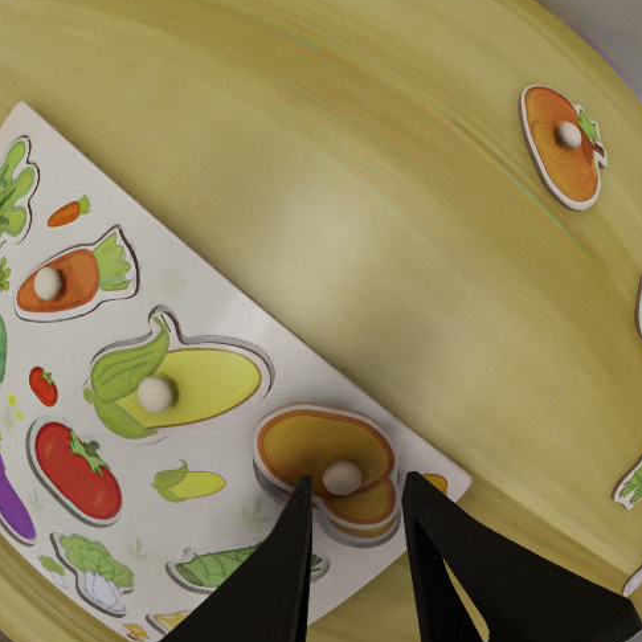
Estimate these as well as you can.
### In this picture, how far from the camera is pixel (264, 172), in millimeters? Just the number.
126

### What is the true 3D distance from pixel (101, 283) to pixel (453, 404), in millimeters? Just the number.
151

### Where along the depth axis is pixel (561, 473), counting from the camera, in millimeters? Just the number.
136

### From the camera, how far is pixel (502, 319), in millimeters? Just the number.
131

